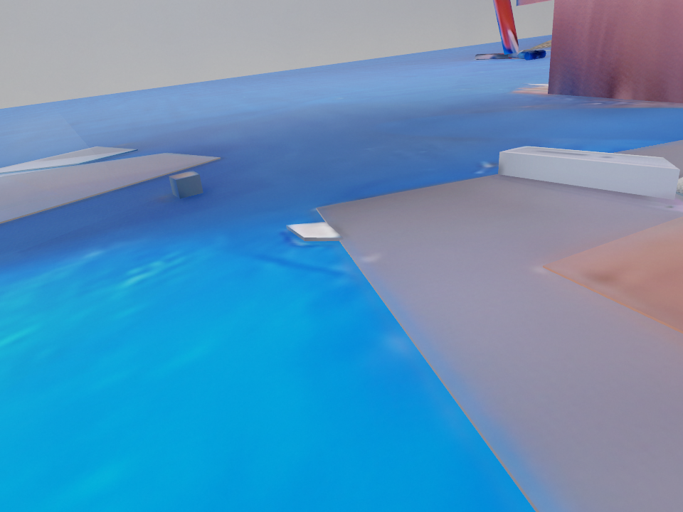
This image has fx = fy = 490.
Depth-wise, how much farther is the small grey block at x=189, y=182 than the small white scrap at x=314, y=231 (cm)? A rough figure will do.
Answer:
12 centimetres.
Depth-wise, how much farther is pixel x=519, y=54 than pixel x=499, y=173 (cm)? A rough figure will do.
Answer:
130 centimetres.
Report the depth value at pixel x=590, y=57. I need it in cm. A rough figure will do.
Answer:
73 centimetres.
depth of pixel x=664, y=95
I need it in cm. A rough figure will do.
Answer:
63 centimetres.
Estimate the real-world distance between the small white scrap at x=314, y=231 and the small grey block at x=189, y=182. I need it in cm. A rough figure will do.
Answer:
18 centimetres.
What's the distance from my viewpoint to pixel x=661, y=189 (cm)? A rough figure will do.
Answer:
30 centimetres.
